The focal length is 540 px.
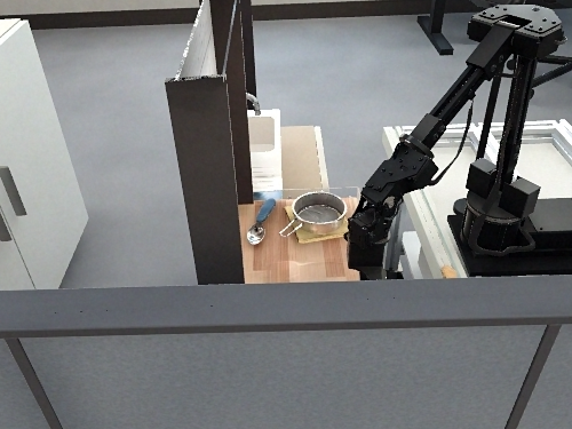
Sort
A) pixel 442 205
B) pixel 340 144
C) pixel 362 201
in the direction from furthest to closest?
pixel 340 144 → pixel 442 205 → pixel 362 201

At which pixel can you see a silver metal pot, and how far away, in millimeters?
(325,209), 1000 millimeters

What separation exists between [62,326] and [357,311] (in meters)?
0.311

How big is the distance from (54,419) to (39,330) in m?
0.168

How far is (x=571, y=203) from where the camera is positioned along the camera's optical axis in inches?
35.96

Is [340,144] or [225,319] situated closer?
[225,319]

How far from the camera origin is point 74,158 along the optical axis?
219.7 centimetres

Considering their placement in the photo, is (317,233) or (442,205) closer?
(317,233)

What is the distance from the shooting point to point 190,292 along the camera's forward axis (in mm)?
596

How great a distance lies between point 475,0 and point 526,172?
1.540 feet

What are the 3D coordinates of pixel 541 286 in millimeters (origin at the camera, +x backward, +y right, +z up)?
(-594, 278, -78)

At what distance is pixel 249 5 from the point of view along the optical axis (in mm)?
1254

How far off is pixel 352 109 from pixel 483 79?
185.1 cm

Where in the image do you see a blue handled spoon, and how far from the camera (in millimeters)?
(253, 233), 955 millimeters

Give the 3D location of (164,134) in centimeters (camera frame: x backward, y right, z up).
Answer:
(-234.3, -53.2, 34.9)

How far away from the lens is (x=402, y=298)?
1.915 feet

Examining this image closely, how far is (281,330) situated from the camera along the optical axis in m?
0.564

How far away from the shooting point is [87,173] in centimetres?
210.4

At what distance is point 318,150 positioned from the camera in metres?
1.343
